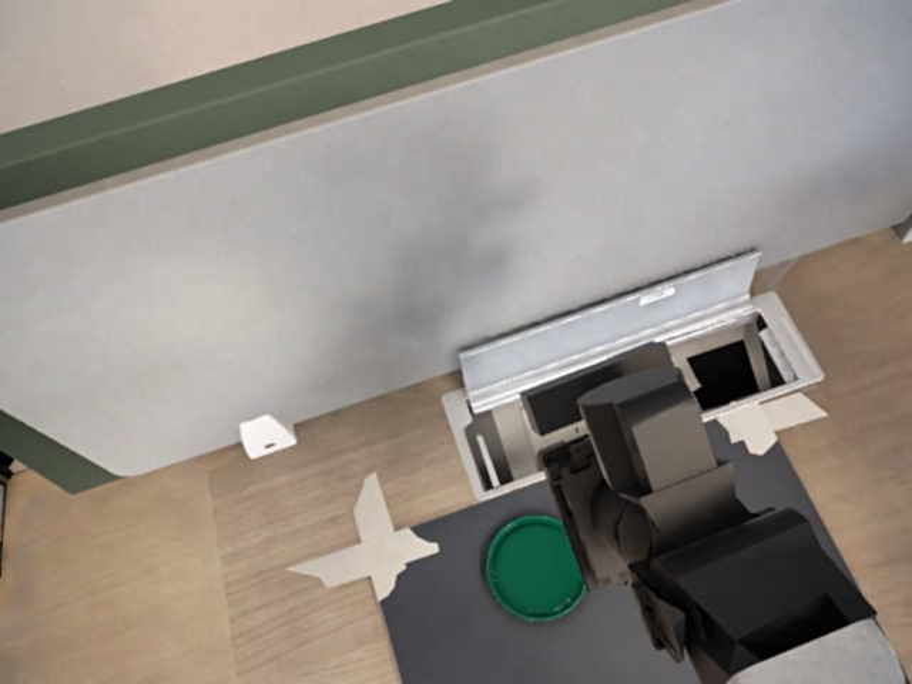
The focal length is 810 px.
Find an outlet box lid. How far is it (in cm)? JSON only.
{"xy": [529, 361], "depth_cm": 79.5}
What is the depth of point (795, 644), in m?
0.34
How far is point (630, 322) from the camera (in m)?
0.80
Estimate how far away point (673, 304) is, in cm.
79.7
